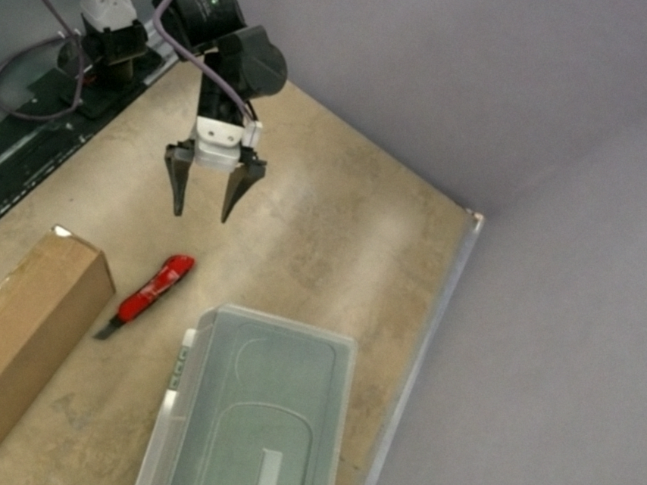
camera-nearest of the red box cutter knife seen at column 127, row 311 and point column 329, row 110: the red box cutter knife seen at column 127, row 311
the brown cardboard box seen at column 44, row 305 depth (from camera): 50 cm
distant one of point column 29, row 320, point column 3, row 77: point column 3, row 77
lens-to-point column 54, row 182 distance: 74 cm
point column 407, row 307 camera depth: 87 cm
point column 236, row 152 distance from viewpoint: 47 cm
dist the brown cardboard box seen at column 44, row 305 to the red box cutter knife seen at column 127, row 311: 19 cm
